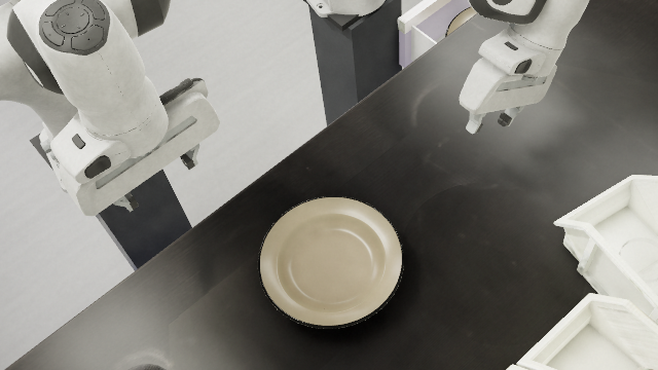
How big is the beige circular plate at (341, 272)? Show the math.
True span ≈ 22.8 cm
Edge pixels: (258, 262), (404, 262)
Span in pixels = 404 - 258 = 146 px
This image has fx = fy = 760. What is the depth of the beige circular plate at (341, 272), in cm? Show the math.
Distance from the camera = focal length × true span / span in pixels = 760 × 22.8 / 146 = 118.7 cm
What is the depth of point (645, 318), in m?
1.023
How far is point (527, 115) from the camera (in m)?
1.358
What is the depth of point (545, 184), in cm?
128.0
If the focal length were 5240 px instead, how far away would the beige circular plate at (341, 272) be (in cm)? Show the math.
Distance from the camera = focal length × true span / span in pixels = 5240 × 22.8 / 146 = 818.3 cm
